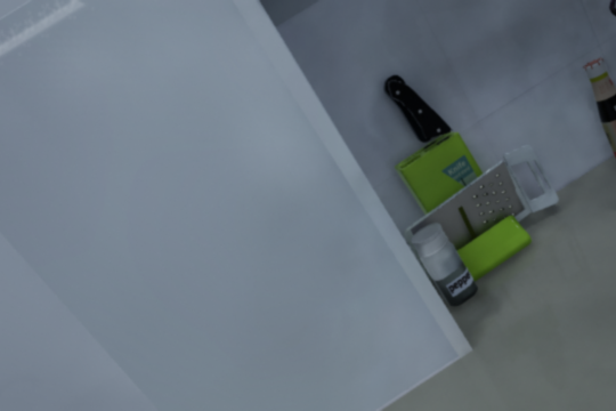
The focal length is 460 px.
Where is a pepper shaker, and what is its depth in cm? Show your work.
Pixel: (443, 275)
Endpoints: (422, 227), (466, 301)
Size in pixels = sqrt((466 - 422)**2 + (301 - 227)**2) = 86 px
Physical size ~ 13.0 cm
Distance = focal length * physical size / size in pixels = 460 * 13.0 / 86 = 69.5 cm
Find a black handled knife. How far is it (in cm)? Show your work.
Pixel: (430, 129)
Endpoints: (388, 83), (440, 135)
Size in pixels = sqrt((440 - 388)**2 + (135 - 83)**2) = 74 px
Physical size ~ 11.7 cm
Distance = focal length * physical size / size in pixels = 460 * 11.7 / 74 = 72.7 cm
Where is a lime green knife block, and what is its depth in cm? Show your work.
Pixel: (426, 169)
Endpoints: (409, 190), (469, 150)
Size in pixels = sqrt((469 - 409)**2 + (190 - 150)**2) = 72 px
Physical size ~ 11.8 cm
Distance = focal length * physical size / size in pixels = 460 * 11.8 / 72 = 75.4 cm
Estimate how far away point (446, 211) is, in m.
0.74
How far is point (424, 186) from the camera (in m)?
0.75
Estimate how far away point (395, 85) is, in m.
0.71
